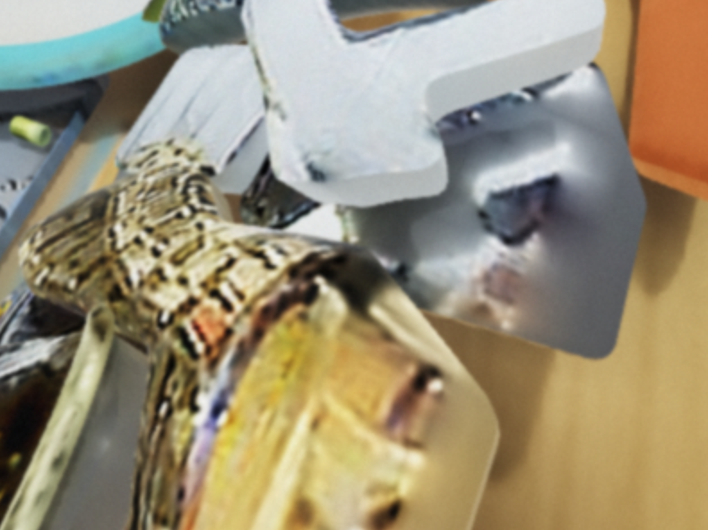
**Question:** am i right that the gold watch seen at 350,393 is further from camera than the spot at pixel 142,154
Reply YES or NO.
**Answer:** NO

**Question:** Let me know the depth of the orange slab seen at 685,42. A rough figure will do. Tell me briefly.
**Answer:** In camera coordinates, the orange slab seen at 685,42 has a depth of 13 centimetres.

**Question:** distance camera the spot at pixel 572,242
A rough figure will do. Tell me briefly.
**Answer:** Measured from the camera, the spot at pixel 572,242 is 8 centimetres away.

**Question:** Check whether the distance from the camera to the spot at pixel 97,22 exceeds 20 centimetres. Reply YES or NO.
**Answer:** NO

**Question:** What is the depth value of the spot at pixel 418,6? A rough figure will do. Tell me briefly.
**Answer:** The range from the camera to the spot at pixel 418,6 is 9 centimetres.

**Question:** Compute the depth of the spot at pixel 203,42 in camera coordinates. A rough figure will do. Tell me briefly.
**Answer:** The spot at pixel 203,42 lies at roughly 10 centimetres from the camera.

